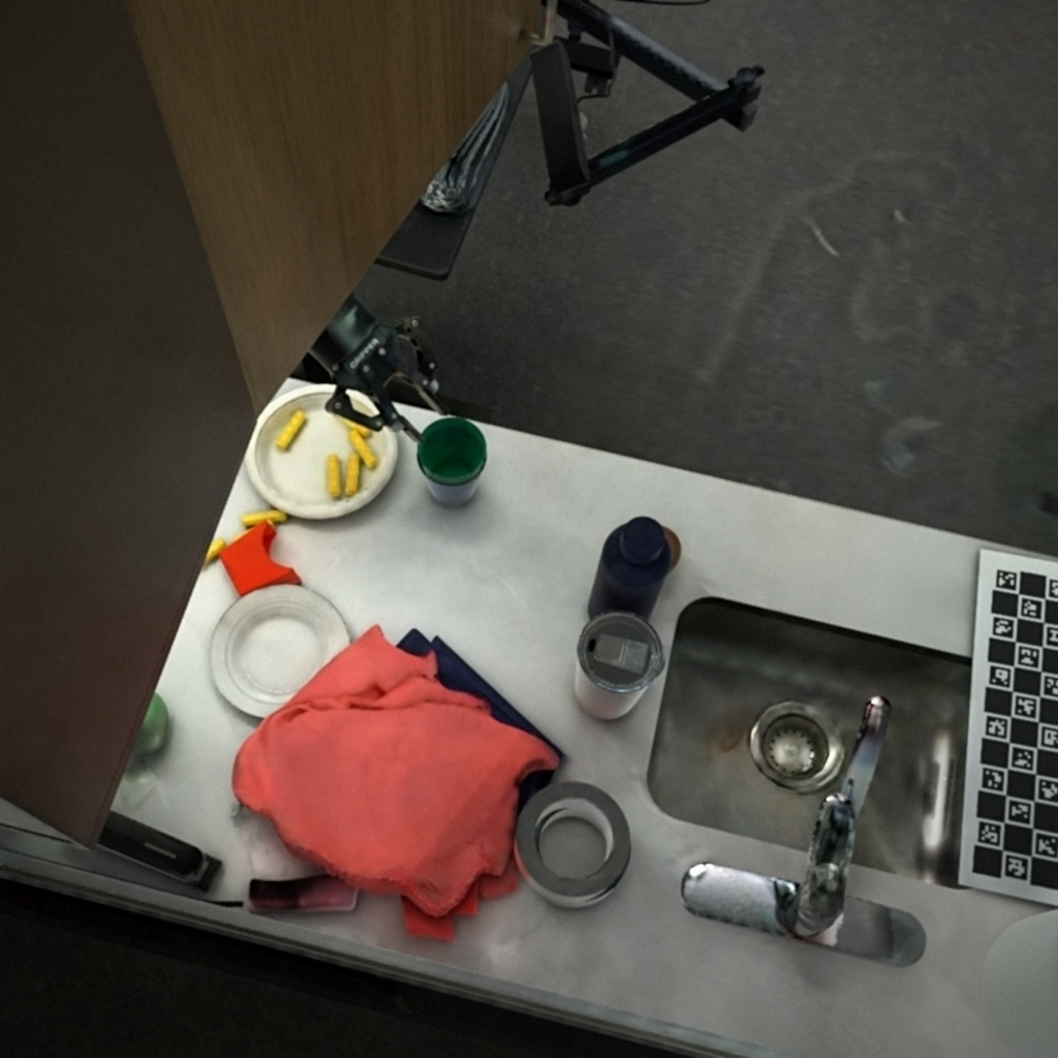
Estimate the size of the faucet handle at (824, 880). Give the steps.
Actual size: about 14.0 cm
Edges: (811, 928), (849, 797)
Size in pixels = sqrt((849 - 811)^2 + (928 - 797)^2) = 136 px
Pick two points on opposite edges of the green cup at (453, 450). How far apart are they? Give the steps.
Actual size: about 7.9 cm
Edges: (417, 450), (486, 450)
Size in pixels = 486 - 417 = 69 px
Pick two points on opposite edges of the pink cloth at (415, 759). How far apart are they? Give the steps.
Actual size: about 23.3 cm
Edges: (339, 878), (460, 692)
Size in pixels = sqrt((460 - 339)^2 + (878 - 692)^2) = 222 px
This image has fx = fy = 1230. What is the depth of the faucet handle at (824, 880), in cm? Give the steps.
Depth = focal length * actual size / size in pixels = 1230 * 14.0 / 136 = 126.6 cm
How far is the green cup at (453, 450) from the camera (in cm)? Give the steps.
Depth = focal length * actual size / size in pixels = 1230 * 7.9 / 69 = 140.8 cm
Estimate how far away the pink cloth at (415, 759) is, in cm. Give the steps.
Depth = focal length * actual size / size in pixels = 1230 * 23.3 / 222 = 129.1 cm
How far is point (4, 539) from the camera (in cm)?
58.2
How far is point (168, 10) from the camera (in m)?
0.610
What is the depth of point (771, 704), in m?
1.542
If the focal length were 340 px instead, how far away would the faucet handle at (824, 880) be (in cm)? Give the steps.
Depth = focal length * actual size / size in pixels = 340 * 14.0 / 136 = 35.0 cm
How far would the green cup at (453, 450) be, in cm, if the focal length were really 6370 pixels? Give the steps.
Depth = focal length * actual size / size in pixels = 6370 * 7.9 / 69 = 729.3 cm
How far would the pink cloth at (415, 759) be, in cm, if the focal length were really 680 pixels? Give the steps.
Depth = focal length * actual size / size in pixels = 680 * 23.3 / 222 = 71.4 cm
